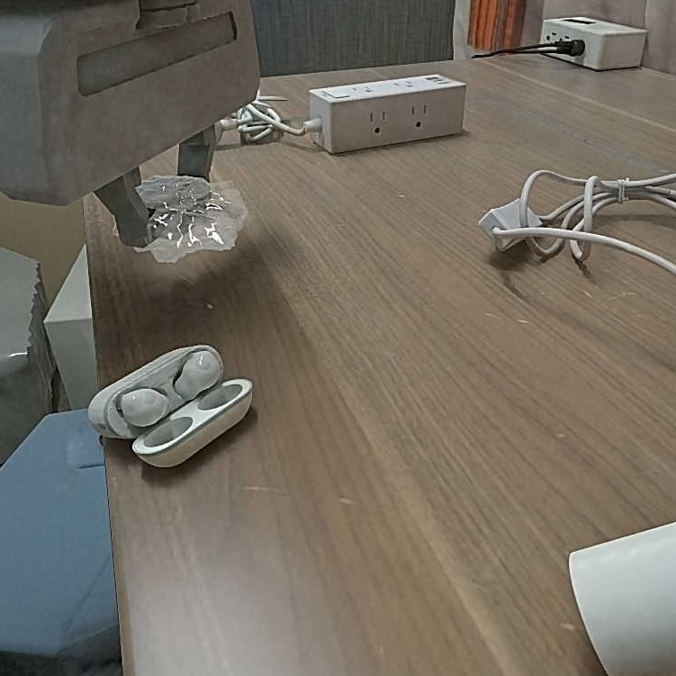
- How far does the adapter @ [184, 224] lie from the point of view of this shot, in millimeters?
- about 328mm
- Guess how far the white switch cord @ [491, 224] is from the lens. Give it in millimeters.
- about 401mm
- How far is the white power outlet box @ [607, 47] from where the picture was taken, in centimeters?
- about 84.9cm
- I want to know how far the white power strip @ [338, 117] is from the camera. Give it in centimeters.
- about 58.3cm
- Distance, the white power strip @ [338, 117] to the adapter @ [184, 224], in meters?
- about 0.305m
